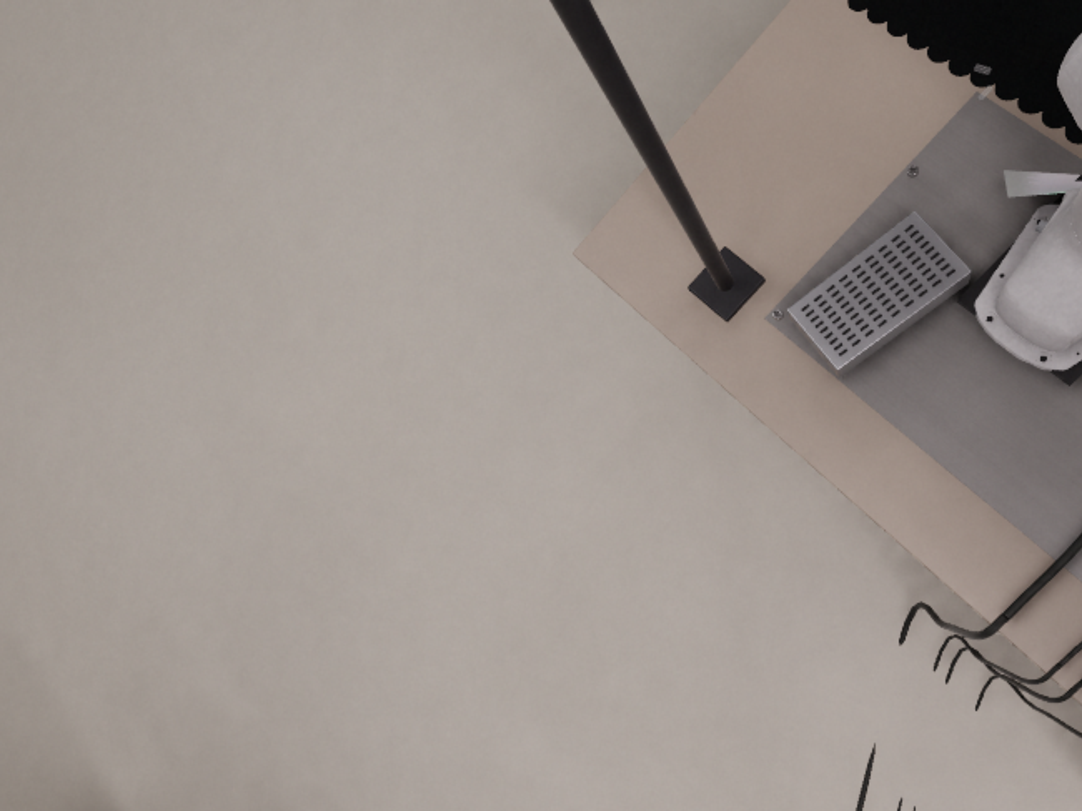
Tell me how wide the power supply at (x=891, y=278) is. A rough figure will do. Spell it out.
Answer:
five inches
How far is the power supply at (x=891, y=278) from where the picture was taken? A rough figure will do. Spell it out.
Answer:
forty-five inches
